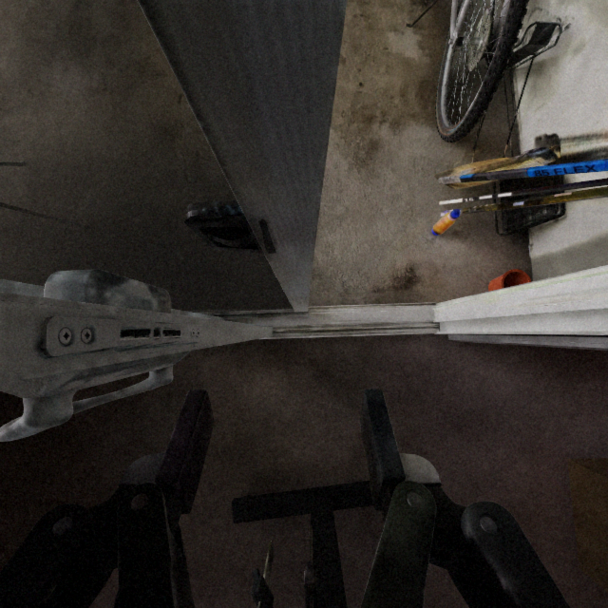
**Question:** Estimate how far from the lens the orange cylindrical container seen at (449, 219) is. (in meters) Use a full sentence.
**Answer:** Looking through the camera, the orange cylindrical container seen at (449, 219) is about 1.27 m away.

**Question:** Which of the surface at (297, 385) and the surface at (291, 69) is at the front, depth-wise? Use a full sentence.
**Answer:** The nearer to the camera, of the surface at (297, 385) and the surface at (291, 69), is the surface at (291, 69).

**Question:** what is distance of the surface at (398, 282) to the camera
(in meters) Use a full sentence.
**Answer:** The distance from the camera to the surface at (398, 282) is 1.39 m.

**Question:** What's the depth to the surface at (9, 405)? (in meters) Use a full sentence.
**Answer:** The range from the camera to the surface at (9, 405) is 1.27 m.

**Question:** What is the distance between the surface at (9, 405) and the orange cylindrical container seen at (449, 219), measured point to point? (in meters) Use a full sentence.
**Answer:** The 3D distance between the surface at (9, 405) and the orange cylindrical container seen at (449, 219) comes to 1.93 m.

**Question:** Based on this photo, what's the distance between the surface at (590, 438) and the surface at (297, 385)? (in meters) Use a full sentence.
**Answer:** The surface at (297, 385) lies at a distance from the surface at (590, 438) of about 1.17 m.

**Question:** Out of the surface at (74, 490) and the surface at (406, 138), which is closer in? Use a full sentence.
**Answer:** Between the surface at (74, 490) and the surface at (406, 138), the one more in the foreground is the surface at (74, 490).

